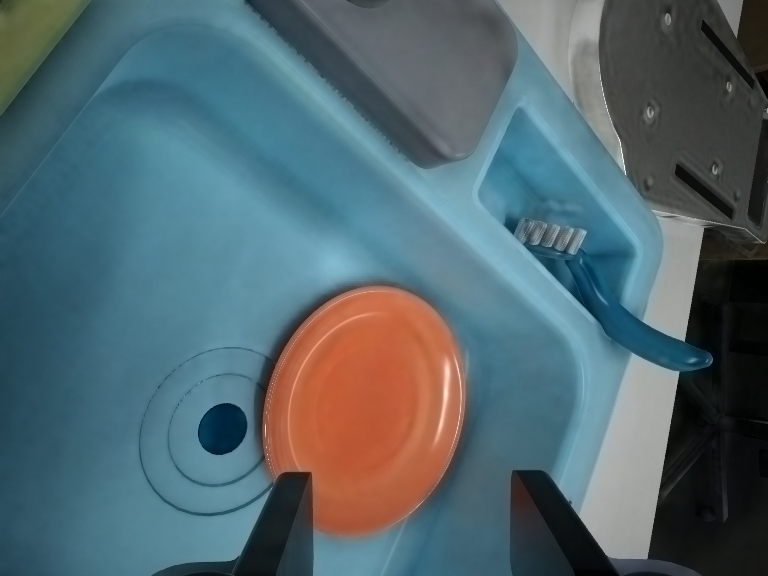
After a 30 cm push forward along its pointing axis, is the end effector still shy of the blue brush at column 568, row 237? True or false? False
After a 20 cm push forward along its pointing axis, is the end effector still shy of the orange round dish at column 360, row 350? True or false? False
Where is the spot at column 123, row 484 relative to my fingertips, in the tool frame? Left by 8.7 cm, down by 2.3 cm and forward by 7.3 cm
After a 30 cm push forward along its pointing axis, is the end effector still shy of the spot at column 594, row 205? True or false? False
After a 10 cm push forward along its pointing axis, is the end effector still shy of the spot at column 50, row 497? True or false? False
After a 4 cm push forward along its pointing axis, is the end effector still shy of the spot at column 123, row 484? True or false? True
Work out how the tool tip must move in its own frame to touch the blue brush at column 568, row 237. Right by 6.6 cm, up by 5.4 cm and forward by 12.4 cm
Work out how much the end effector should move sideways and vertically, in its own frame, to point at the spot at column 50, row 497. Left by 10.3 cm and down by 2.2 cm
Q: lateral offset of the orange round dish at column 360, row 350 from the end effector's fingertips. Left by 1.5 cm
